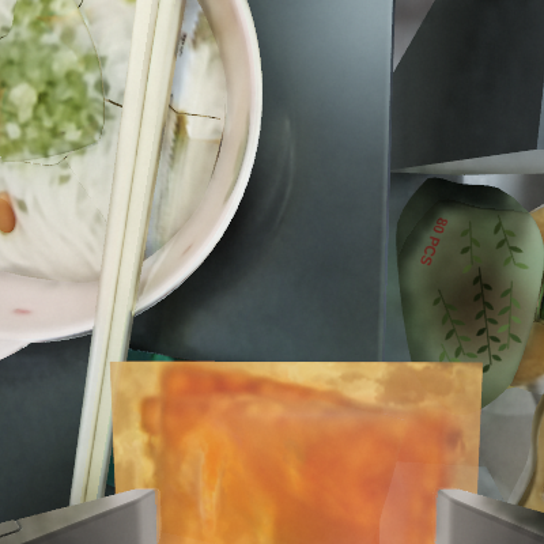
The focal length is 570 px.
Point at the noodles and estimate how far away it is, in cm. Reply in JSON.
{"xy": [44, 119], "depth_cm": 18.7}
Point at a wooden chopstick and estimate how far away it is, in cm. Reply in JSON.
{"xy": [174, 8], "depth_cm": 16.2}
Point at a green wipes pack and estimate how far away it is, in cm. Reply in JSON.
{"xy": [454, 313], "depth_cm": 63.9}
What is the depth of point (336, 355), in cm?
24.1
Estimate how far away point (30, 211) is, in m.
0.199
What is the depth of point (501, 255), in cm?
62.0
